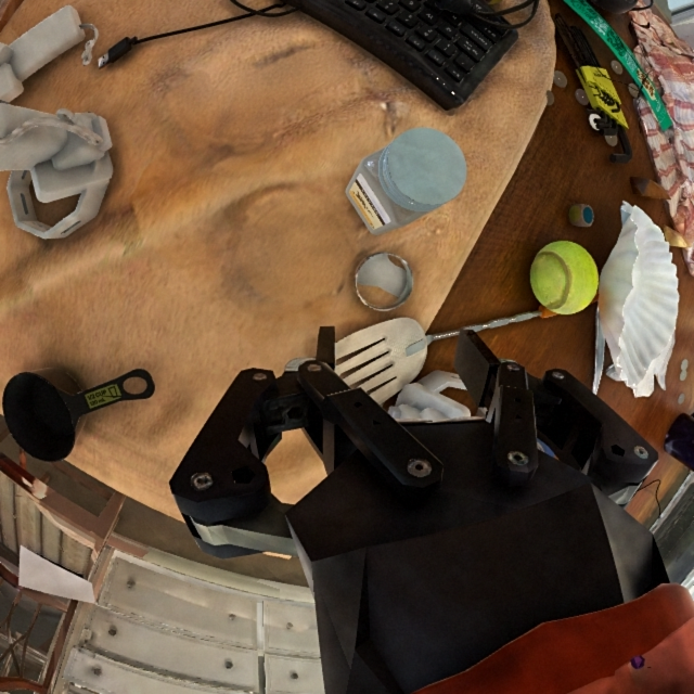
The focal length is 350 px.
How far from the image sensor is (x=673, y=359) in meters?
0.372

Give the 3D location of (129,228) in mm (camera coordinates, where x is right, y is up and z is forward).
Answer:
(-162, 89, 216)

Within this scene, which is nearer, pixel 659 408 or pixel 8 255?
pixel 8 255

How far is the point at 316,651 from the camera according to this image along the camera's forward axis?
1.084 meters

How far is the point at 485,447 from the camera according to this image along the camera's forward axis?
8.8 cm

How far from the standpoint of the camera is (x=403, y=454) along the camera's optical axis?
7.7 centimetres

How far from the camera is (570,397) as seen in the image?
0.355 ft

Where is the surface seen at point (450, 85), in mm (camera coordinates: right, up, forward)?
(78, 196, 203)

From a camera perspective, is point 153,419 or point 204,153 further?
point 153,419

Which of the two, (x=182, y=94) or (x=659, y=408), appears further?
(x=659, y=408)

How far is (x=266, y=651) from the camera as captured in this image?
1005 mm

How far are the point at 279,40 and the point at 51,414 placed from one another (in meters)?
0.374

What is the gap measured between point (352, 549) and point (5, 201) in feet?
1.200

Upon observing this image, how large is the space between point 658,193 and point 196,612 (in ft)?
5.765

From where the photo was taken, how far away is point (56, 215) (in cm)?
19.9

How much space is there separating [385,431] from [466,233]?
23.0 cm

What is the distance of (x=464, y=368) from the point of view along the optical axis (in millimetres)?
156
